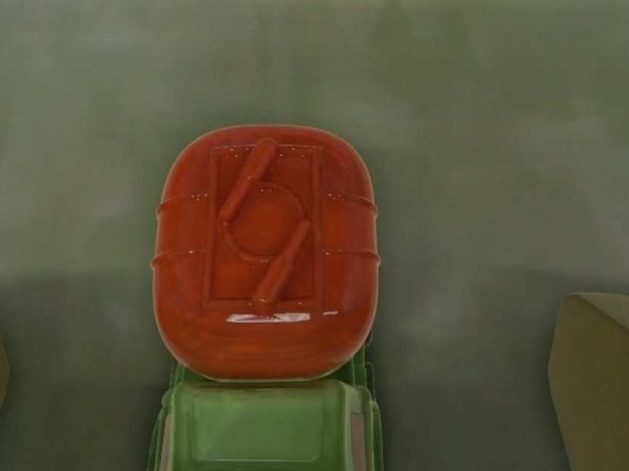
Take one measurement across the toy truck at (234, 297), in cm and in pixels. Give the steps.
Physical size ≈ 2.4 cm
Edges: (153, 297), (377, 297)
Size in the image = 377 - 153 = 224 px
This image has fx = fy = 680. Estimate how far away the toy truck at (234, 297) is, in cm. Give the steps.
Distance from the camera = focal length · physical size / size in the image = 680 · 2.4 / 224 = 7.3 cm
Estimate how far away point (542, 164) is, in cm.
11.7
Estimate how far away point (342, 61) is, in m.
0.126
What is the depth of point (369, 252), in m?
0.073
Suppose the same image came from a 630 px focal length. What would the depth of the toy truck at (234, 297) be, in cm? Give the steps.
Distance from the camera = focal length · physical size / size in the image = 630 · 2.4 / 224 = 6.8 cm
